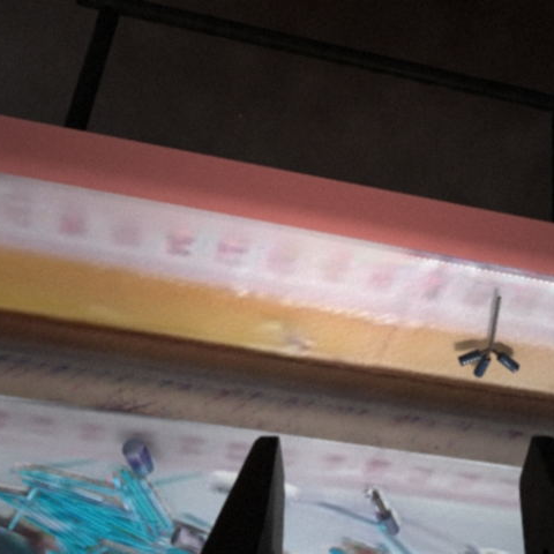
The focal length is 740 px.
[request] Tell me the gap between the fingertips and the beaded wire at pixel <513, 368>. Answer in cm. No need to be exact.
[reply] About 6 cm from the beaded wire at pixel <513, 368>.
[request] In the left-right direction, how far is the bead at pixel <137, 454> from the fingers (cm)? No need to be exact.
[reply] Something like 5 cm left.
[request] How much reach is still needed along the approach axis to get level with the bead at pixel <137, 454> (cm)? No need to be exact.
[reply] Roughly 2 cm ahead of the tips.
